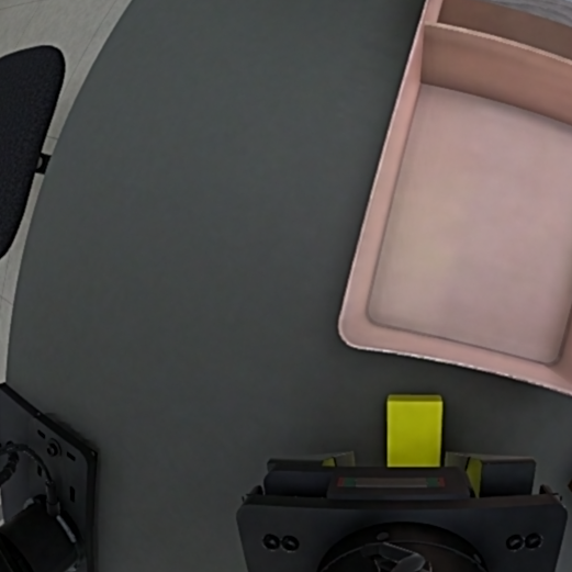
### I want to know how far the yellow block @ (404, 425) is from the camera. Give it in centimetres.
Roughly 19.2 centimetres from the viewpoint.

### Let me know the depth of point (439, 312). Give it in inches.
7.7 inches.

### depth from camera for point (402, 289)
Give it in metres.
Roughly 0.201 metres.

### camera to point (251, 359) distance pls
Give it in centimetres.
Around 23.1 centimetres.

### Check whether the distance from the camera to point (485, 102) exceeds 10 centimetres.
yes

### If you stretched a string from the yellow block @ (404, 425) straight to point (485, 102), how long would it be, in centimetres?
It's about 18.1 centimetres.

